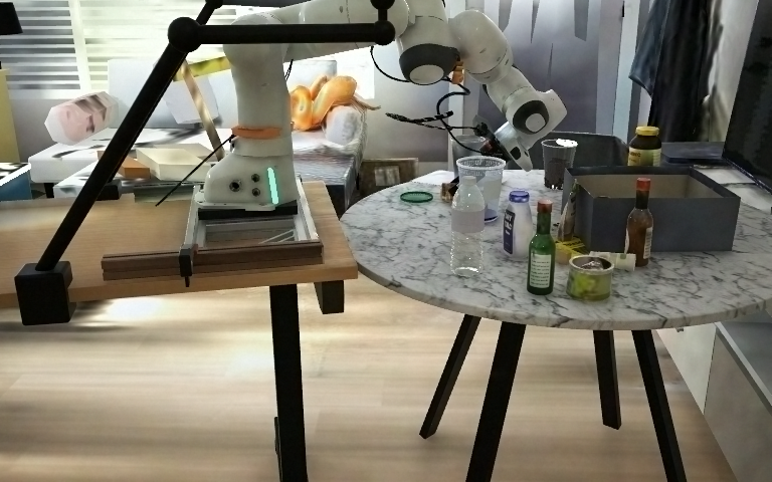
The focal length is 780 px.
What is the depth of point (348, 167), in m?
3.67
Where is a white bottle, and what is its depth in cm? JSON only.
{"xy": [517, 217], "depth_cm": 158.5}
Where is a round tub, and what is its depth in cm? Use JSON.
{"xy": [592, 280], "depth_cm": 139.6}
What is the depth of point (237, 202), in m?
1.62
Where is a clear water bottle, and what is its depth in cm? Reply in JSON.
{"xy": [462, 257], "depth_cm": 151.6}
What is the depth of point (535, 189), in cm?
212.2
